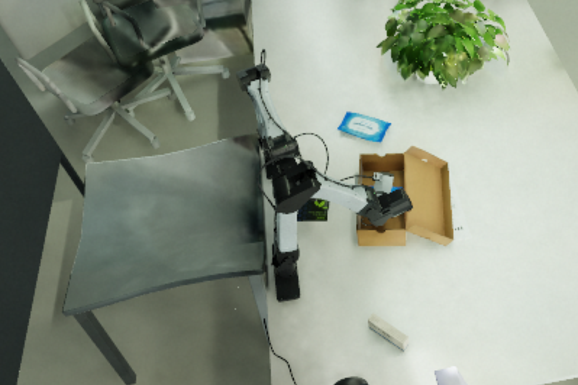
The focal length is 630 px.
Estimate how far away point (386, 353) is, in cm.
173.1
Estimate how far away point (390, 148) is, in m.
2.21
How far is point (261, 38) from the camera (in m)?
2.68
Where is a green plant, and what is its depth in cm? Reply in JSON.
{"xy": [420, 39], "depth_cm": 216.6}
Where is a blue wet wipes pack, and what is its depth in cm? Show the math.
Position in the image: (368, 129)
Edge pixels: (343, 119), (385, 133)
Apparent size = sqrt((385 - 343)^2 + (133 - 119)^2) = 44 px
Physical size: about 16.4 cm
Distance = focal length * physical size / apparent size = 630 * 16.4 / 44 = 234.8 cm
